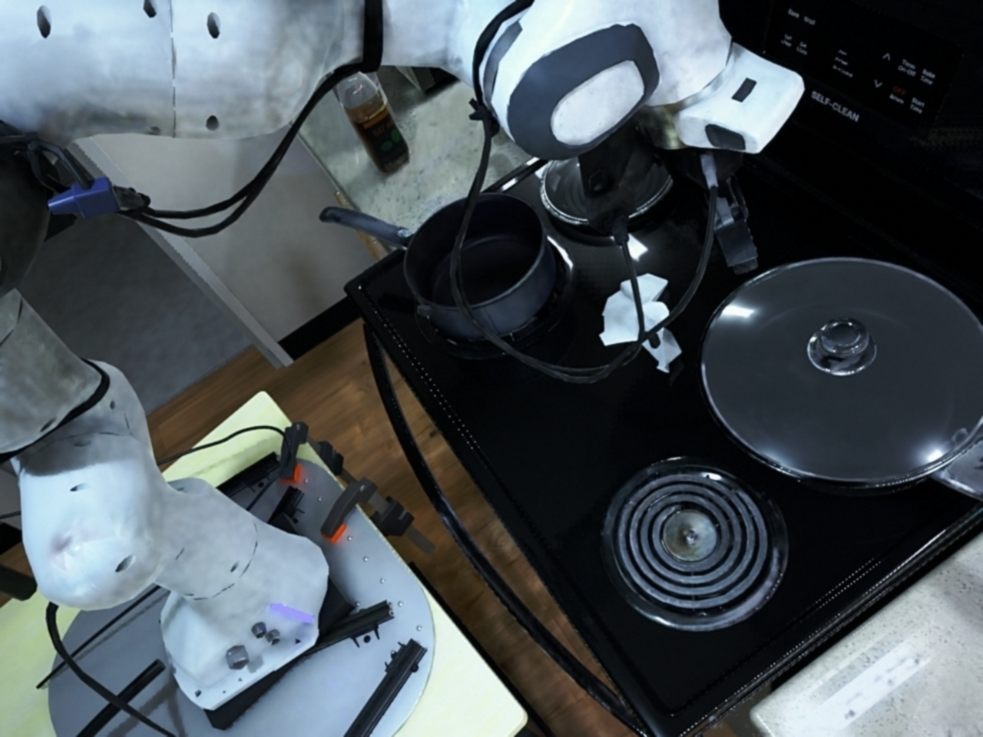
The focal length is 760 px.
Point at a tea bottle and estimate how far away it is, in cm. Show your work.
Pixel: (380, 150)
Endpoints: (355, 131), (390, 113)
Size in pixels = √((390 - 355)² + (131 - 113)²) = 39 px
Actual size ≈ 6.7 cm
Depth = focal length × actual size / size in pixels = 760 × 6.7 / 39 = 130.6 cm
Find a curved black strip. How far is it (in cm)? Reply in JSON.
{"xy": [613, 702], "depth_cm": 77.6}
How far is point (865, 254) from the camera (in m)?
0.907
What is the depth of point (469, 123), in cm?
135.0
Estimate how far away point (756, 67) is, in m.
0.559
